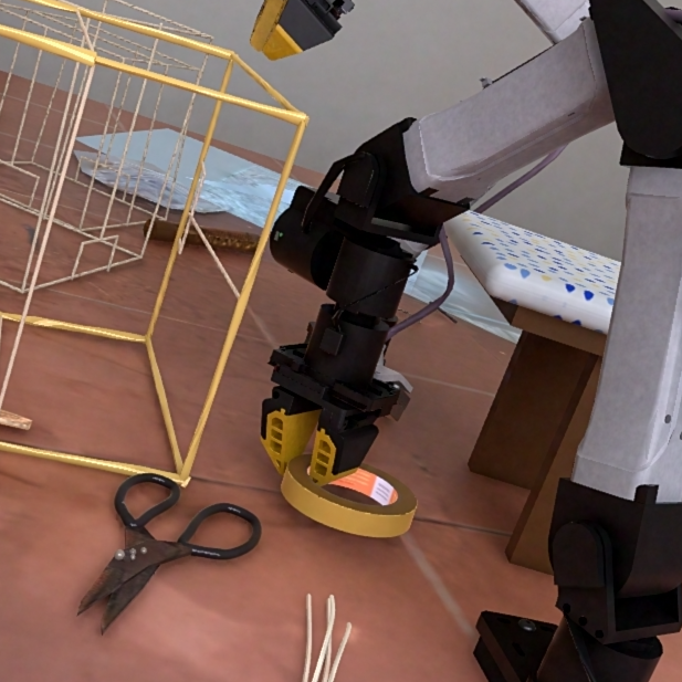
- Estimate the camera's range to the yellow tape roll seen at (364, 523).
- Roughly 0.869 m from the viewpoint.
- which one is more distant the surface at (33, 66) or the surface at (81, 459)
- the surface at (33, 66)
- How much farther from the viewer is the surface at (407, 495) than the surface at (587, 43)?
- The surface at (407, 495) sits 0.205 m further back.
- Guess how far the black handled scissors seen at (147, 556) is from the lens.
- It's roughly 0.754 m from the lens.
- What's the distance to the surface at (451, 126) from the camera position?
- Estimated at 0.810 m.
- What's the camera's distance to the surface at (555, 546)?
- That's 0.688 m.
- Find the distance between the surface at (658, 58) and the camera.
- Roughly 0.666 m.
